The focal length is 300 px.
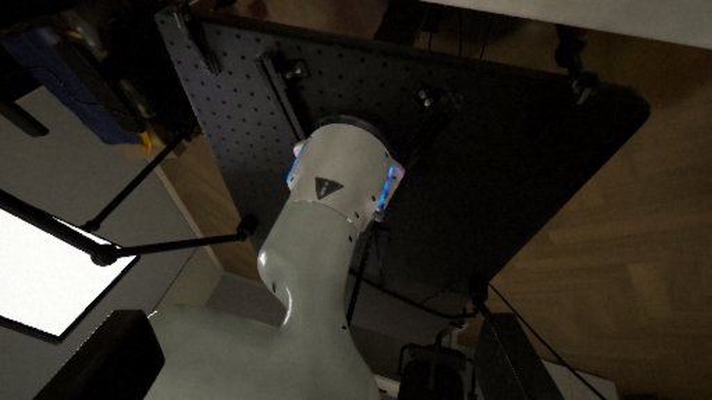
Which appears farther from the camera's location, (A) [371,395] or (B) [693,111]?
(B) [693,111]

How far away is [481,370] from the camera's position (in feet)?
0.251

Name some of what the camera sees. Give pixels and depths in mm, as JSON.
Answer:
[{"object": "light stand tripod", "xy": [184, 134], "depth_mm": 945}]

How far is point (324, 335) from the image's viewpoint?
281mm

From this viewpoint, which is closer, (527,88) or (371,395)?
(371,395)

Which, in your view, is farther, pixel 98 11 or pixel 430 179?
pixel 98 11

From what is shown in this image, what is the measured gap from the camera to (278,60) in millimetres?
418

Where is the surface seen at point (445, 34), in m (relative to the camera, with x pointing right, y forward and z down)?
(0.322, 1.077, -0.597)

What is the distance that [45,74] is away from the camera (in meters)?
0.976

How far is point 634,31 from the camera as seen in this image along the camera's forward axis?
0.356 m

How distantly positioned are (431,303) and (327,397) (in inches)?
29.75

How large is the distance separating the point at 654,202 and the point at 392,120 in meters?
1.596

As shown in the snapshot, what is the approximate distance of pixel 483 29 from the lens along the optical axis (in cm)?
103.5

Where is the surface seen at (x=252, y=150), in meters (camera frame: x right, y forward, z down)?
(-0.207, 0.598, -0.099)

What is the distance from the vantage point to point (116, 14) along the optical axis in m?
0.890

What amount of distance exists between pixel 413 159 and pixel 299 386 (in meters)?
0.334

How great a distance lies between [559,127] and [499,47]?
2.800 ft

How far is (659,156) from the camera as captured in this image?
47.28 inches
